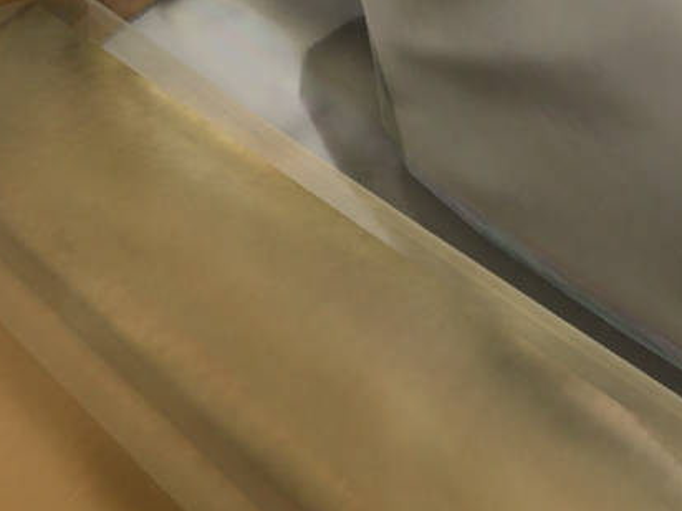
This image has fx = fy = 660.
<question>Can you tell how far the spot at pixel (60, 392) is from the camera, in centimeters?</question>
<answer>11.6 cm</answer>
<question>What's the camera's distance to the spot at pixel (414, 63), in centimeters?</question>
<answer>12.9 cm</answer>
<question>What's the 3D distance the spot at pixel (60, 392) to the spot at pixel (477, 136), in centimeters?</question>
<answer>8.5 cm</answer>
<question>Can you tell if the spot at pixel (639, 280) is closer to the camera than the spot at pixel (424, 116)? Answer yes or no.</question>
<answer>yes</answer>
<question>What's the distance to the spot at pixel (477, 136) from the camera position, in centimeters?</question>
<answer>12.3 cm</answer>
